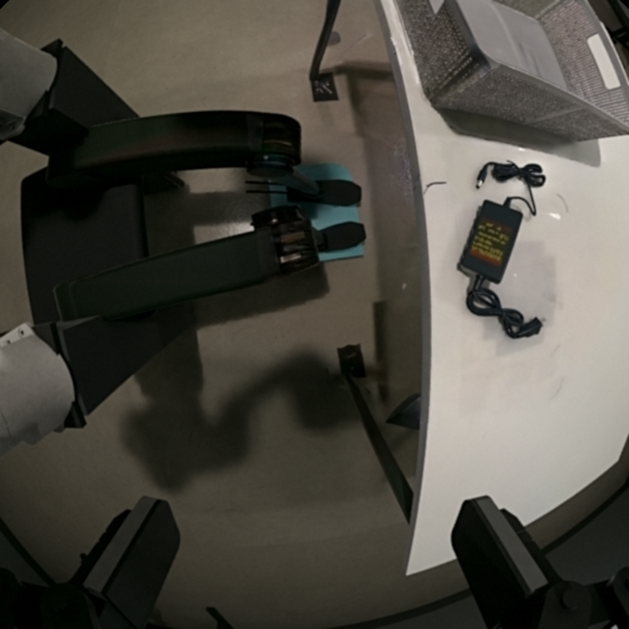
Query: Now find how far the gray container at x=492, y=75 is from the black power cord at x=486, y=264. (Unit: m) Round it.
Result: Roughly 0.20 metres
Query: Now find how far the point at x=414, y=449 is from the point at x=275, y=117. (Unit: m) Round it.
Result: Roughly 1.39 metres
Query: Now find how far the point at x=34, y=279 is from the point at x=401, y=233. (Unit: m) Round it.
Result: Roughly 1.19 metres
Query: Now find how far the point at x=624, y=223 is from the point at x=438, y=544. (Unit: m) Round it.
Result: Roughly 0.74 metres
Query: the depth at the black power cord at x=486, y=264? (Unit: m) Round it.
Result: Roughly 0.29 metres
